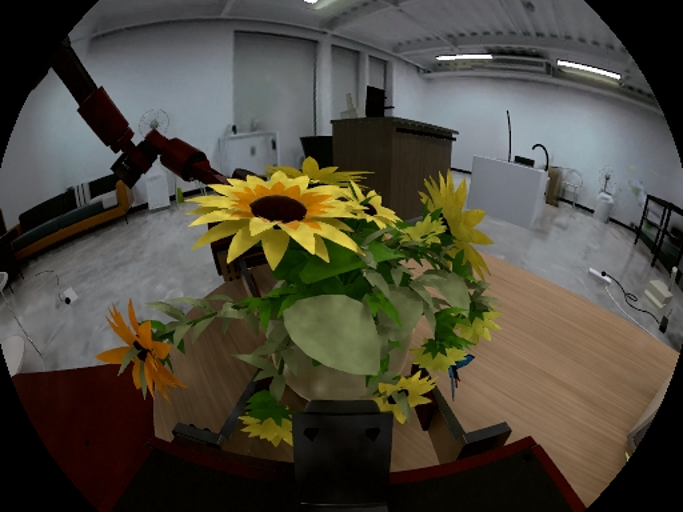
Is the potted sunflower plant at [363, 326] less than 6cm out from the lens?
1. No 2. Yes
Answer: 1
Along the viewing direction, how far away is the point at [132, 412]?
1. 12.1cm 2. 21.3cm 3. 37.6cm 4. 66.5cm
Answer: 2
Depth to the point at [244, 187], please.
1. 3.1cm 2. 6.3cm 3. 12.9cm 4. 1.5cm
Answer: 3
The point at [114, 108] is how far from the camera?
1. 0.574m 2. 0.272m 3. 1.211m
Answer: 2
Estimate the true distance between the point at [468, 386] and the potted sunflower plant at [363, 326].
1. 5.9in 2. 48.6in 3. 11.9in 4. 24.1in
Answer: 1
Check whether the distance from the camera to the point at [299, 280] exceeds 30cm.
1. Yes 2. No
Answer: 2
